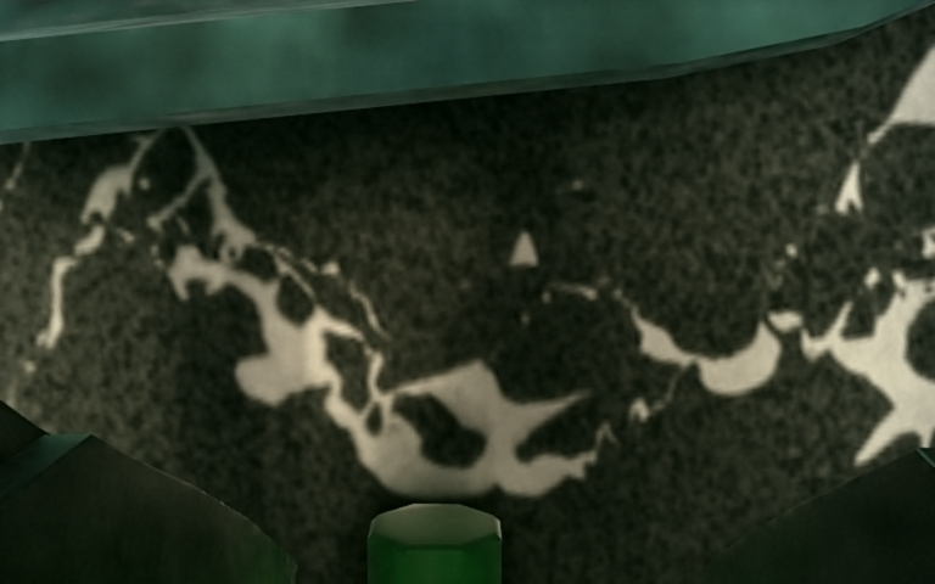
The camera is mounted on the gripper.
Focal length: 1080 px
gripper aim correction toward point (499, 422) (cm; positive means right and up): [0.4, 0.1]
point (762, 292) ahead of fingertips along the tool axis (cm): 2.7
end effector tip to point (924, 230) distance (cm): 6.5
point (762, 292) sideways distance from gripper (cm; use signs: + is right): 3.4
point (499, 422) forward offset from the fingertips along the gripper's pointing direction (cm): 2.1
